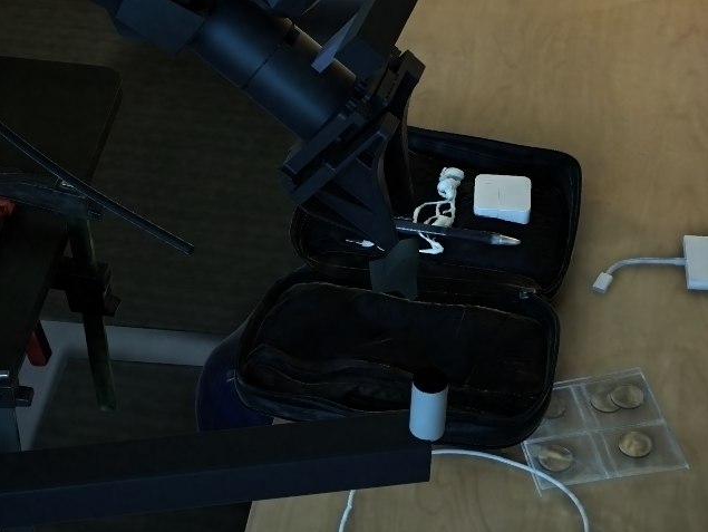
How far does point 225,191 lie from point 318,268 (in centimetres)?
128.3

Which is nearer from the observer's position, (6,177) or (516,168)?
(6,177)

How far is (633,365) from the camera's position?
1.30 m

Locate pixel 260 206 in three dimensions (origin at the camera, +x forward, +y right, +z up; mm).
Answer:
(2597, -138, 87)

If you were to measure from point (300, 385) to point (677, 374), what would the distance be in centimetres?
27.9

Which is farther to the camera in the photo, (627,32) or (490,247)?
(627,32)

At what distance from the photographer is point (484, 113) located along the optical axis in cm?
152.5

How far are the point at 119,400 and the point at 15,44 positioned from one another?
828 millimetres

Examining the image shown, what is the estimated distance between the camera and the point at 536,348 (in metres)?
1.29

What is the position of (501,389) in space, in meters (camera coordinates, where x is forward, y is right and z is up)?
(1.255, 0.105, -0.088)

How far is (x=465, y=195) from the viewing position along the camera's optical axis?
55.59 inches

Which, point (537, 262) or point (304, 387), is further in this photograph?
point (537, 262)

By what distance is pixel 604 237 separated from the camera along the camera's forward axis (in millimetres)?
1407

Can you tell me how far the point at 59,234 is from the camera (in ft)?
4.35

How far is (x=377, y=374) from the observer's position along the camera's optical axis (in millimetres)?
1259

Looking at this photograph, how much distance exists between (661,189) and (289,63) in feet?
1.39

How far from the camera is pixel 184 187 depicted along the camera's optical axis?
2.62m

